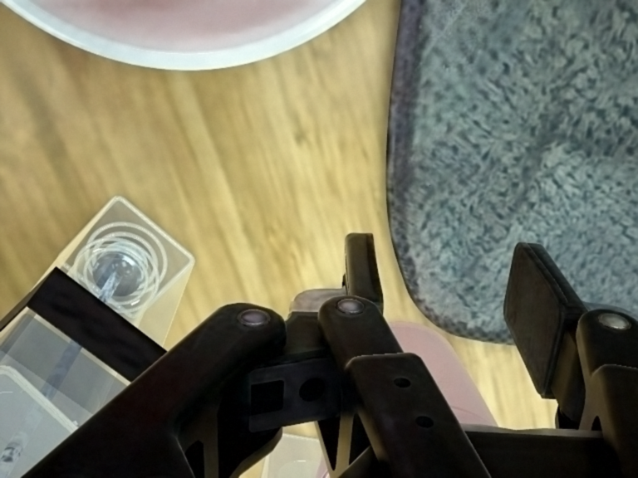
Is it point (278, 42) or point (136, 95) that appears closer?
point (278, 42)

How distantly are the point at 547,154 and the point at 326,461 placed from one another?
0.552ft

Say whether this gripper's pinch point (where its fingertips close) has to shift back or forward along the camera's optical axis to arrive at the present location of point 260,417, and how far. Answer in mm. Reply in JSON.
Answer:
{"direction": "back", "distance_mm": 51}

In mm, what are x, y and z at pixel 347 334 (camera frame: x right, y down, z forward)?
(5, 17, 116)

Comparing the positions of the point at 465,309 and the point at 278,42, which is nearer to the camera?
the point at 278,42

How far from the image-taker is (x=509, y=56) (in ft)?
0.77

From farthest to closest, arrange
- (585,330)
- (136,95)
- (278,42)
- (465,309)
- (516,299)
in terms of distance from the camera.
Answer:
(465,309), (136,95), (278,42), (516,299), (585,330)

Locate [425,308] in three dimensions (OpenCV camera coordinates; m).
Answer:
(0.045, 0.029, 0.281)

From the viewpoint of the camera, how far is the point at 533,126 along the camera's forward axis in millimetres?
244

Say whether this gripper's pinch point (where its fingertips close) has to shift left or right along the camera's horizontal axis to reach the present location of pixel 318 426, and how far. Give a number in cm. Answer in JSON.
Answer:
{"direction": "left", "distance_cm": 3.1}

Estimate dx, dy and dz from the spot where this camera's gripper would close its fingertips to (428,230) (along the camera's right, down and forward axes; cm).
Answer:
(1.2, -1.2, 9.1)

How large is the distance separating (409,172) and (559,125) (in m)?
0.06

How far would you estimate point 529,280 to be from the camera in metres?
0.16

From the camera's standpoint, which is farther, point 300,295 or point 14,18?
point 14,18

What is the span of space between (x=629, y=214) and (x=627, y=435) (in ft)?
0.62

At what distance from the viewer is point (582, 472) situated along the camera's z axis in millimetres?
92

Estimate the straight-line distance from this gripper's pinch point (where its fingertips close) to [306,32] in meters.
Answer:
0.08

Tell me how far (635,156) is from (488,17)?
0.08m

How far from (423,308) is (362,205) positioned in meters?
0.05

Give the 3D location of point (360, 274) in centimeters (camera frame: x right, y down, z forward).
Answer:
(0.9, 0.8, 14.4)

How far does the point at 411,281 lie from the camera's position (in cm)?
27.6

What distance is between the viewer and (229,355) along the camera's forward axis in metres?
0.11

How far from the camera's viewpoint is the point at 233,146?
256 millimetres

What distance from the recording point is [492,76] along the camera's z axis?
0.24m

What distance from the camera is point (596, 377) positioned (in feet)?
0.35

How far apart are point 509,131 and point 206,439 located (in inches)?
7.12

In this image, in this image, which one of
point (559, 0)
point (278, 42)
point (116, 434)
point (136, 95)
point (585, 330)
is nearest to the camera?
point (116, 434)
